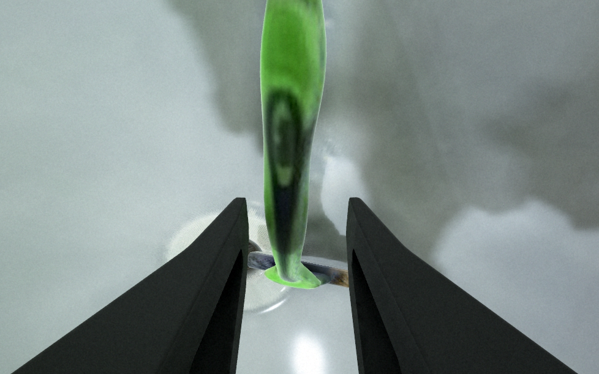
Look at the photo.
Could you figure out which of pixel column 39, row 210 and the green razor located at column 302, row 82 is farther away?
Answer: Pixel column 39, row 210
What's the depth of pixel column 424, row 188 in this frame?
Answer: 0.14m
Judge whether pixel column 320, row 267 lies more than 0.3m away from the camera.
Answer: No
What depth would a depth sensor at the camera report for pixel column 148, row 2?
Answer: 0.09m
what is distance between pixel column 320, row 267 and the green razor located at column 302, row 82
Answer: 0.09m
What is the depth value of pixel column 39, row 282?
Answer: 0.15m
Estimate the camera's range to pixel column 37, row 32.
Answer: 0.09m
